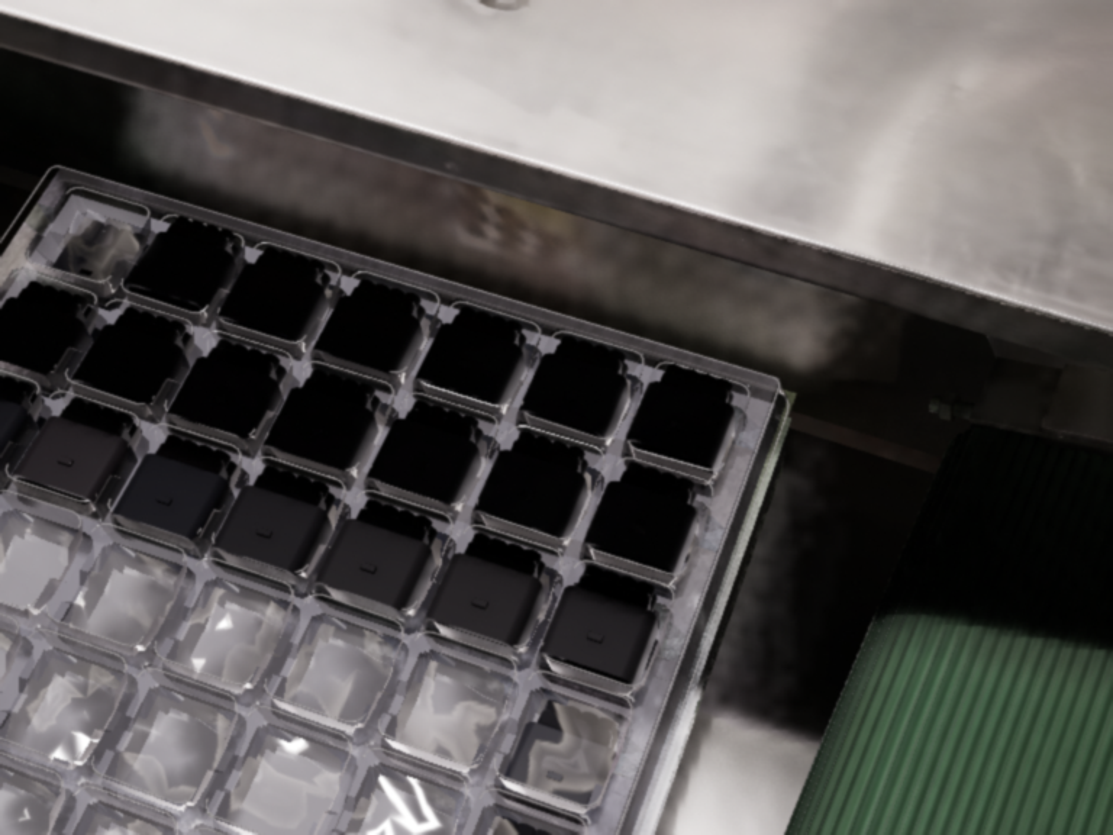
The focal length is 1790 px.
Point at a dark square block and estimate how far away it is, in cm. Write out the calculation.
Location: (510, 579)
Opposite edges: (445, 573), (543, 605)
Size in the image = √((543 − 445)² + (605 − 573)²) = 103 px
Real size ≈ 5.3 cm
Depth = focal length × real size / size in the image = 1790 × 5.3 / 103 = 92.1 cm
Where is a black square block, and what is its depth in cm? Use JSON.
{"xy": [297, 525], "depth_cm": 91.8}
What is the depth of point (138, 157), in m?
1.095
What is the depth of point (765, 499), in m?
0.996
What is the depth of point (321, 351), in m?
0.976
